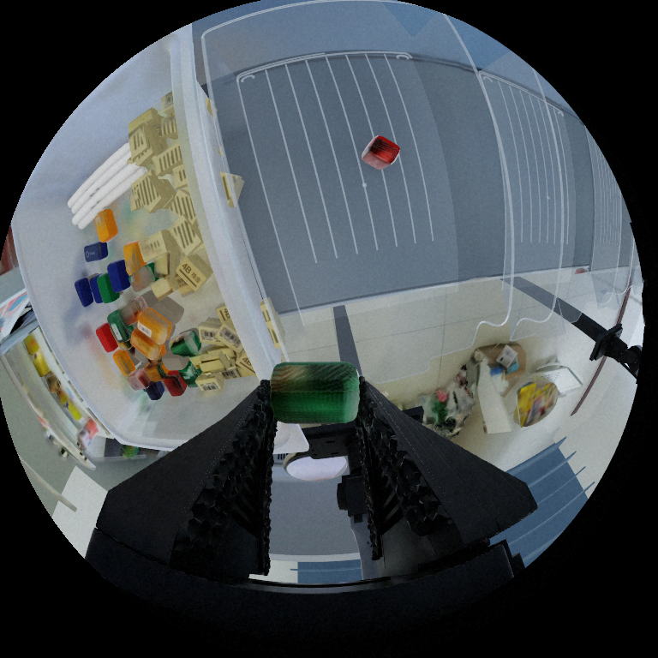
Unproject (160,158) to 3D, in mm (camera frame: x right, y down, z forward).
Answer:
(-148, -149, 125)

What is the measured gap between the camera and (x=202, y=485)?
0.103ft

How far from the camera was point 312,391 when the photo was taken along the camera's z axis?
0.272 feet

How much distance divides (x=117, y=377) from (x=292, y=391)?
30.8cm

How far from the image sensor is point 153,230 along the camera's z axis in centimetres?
18.4

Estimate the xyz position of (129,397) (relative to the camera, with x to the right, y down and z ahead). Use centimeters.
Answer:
(-28.0, 9.7, 23.0)

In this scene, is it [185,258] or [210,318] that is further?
[210,318]

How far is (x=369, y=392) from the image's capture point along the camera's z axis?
3.12 inches

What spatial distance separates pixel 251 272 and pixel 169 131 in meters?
0.169

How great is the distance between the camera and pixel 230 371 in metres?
0.245

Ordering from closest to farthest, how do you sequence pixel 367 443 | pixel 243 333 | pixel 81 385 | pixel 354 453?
pixel 367 443 → pixel 243 333 → pixel 81 385 → pixel 354 453

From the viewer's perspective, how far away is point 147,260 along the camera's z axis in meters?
0.162

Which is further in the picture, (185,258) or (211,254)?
(185,258)

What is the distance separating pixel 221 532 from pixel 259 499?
36mm

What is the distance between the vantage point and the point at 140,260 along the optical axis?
7.29 inches

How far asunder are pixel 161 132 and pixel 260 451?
26.4 cm

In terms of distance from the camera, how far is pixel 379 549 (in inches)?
2.00
